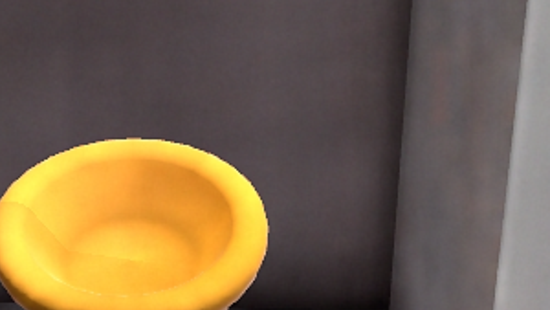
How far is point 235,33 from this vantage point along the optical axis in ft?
1.134

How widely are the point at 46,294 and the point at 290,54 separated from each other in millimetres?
215

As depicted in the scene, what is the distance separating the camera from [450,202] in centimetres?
29.1

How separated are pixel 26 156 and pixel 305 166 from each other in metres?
0.084

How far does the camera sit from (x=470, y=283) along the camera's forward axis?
0.269 metres

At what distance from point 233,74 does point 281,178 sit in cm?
3.5

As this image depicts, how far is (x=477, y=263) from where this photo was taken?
263 mm

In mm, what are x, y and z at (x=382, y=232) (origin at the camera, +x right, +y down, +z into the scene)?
(33, 24, 364)

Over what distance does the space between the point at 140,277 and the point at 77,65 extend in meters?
0.199

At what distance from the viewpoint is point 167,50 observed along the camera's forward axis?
1.133 ft

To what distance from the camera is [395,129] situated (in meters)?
0.356

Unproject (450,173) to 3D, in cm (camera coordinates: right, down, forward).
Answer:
(4.3, 0.5, 29.2)

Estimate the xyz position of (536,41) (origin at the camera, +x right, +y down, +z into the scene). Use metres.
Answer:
(0.051, -0.022, 0.237)

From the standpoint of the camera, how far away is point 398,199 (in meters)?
0.360

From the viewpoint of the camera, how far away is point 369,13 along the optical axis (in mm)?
347

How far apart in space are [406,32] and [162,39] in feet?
0.234

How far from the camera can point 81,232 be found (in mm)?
161
